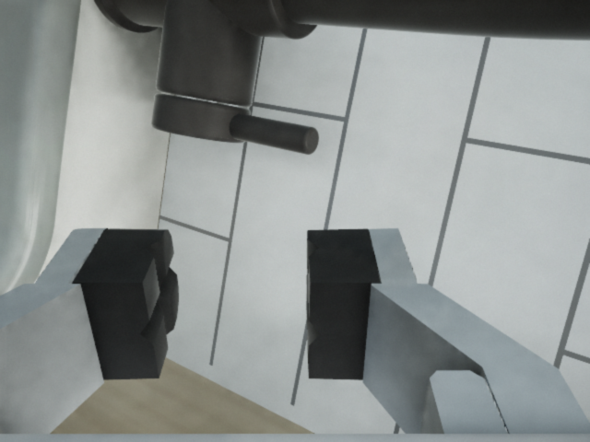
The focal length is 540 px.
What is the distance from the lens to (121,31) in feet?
0.580

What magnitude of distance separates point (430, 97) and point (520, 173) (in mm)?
33

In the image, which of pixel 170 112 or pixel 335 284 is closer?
pixel 335 284

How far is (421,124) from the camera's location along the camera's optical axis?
0.156 metres

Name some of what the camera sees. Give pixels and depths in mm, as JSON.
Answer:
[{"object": "tap lever", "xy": [239, 120], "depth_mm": 152}]

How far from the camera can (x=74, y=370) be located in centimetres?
7.4

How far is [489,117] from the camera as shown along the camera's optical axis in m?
0.146

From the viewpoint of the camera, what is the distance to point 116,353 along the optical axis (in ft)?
0.254

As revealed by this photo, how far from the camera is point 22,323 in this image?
64mm

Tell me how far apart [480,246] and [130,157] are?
12.3cm

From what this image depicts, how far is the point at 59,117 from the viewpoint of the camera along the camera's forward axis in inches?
6.25

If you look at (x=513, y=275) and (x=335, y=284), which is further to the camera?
(x=513, y=275)

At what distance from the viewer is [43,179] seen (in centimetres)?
15.9

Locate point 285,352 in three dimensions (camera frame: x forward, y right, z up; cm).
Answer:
(18.6, -0.3, -4.6)

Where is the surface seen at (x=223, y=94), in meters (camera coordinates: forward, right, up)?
(0.150, -0.020, 0.036)

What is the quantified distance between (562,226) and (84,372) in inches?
4.69

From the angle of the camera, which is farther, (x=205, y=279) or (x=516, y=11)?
(x=205, y=279)

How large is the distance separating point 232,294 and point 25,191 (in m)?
0.077
